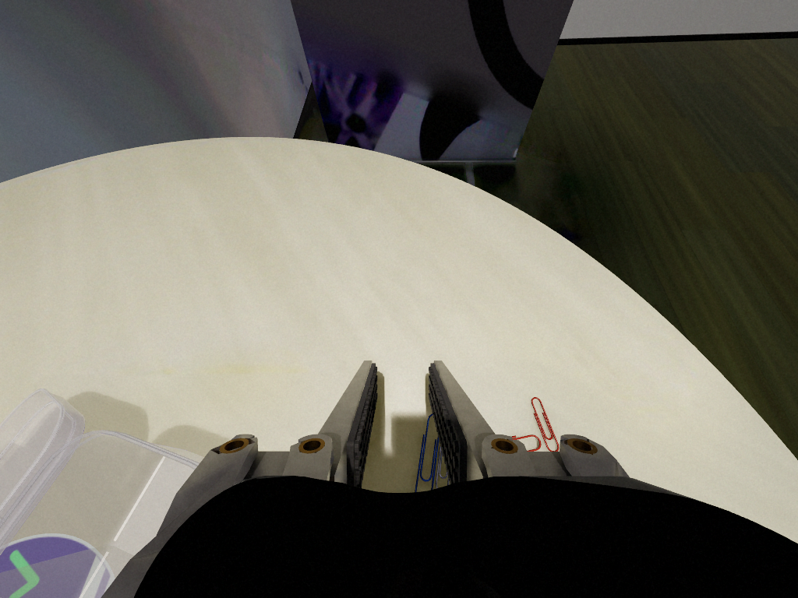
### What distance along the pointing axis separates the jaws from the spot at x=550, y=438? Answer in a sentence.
Moving straight along its axis, the tool tip reaches the level of the spot at x=550, y=438 after 1.8 centimeters.

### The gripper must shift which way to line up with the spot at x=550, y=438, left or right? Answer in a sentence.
For alignment with the spot at x=550, y=438, the direction of travel is right.

